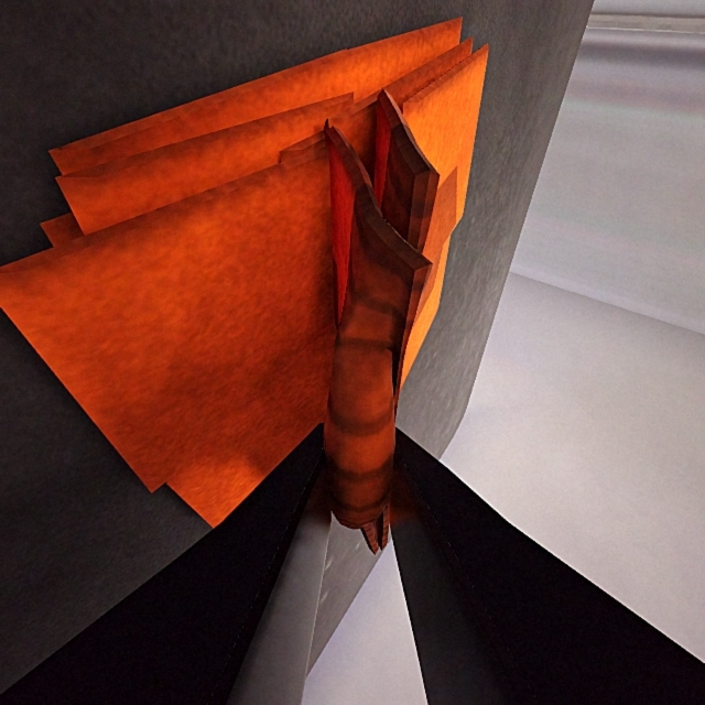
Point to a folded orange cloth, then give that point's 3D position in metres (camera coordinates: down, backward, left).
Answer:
(274, 208), at (-0.037, -0.099, 0.020)

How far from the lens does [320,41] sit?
0.377 ft

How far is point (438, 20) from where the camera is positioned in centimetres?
15.9

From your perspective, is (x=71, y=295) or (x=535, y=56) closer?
(x=71, y=295)

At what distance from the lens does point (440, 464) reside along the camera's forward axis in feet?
0.21

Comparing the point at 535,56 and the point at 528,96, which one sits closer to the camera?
the point at 535,56

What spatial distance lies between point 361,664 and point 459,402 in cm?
40.1

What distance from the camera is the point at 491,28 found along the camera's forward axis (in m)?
0.20

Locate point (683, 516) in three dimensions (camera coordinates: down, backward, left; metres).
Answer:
(0.273, -0.646, -0.553)

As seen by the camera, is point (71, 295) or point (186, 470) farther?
point (186, 470)

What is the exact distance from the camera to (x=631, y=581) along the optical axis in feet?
1.92

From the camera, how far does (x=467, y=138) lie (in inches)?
6.47

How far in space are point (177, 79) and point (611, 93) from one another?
3.220 feet

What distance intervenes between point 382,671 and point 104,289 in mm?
639

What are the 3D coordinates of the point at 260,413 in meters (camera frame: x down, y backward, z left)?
(0.021, -0.133, 0.032)

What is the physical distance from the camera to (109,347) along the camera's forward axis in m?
0.08

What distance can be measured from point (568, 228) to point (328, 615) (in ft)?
3.21

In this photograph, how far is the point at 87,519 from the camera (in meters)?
0.12
